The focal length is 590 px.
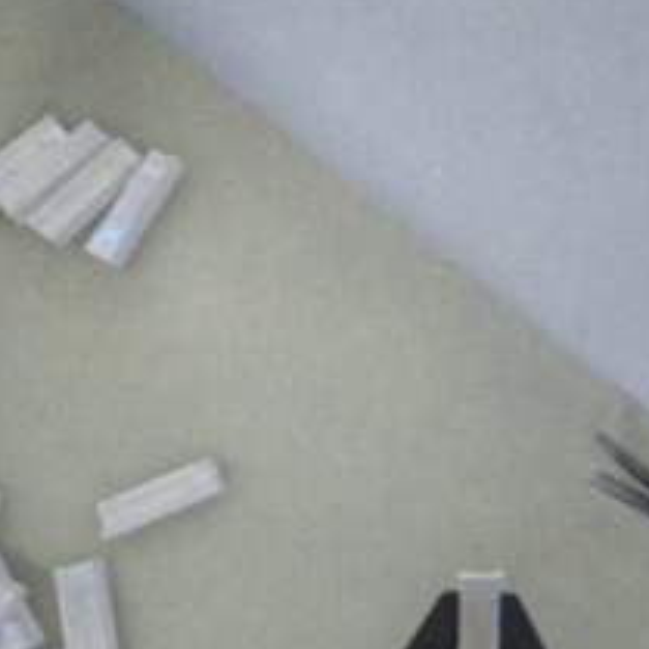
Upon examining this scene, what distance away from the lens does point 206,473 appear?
0.481ft

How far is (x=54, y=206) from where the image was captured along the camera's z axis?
17.6 centimetres

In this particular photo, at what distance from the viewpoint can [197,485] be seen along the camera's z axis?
146 mm

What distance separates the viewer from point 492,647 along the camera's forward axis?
9.4cm

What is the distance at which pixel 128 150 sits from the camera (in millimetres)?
177

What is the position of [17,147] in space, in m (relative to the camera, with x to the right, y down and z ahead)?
(-0.071, -0.043, 0.183)

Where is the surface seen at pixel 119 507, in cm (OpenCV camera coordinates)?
(-4.2, 4.3, 14.9)

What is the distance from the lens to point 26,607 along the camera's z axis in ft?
0.49

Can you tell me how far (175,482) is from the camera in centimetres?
14.8

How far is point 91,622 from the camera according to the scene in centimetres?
14.3

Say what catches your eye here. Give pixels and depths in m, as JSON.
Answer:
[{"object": "pale rectangular block", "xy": [20, 156], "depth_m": 0.183}]

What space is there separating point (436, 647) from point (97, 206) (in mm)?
141
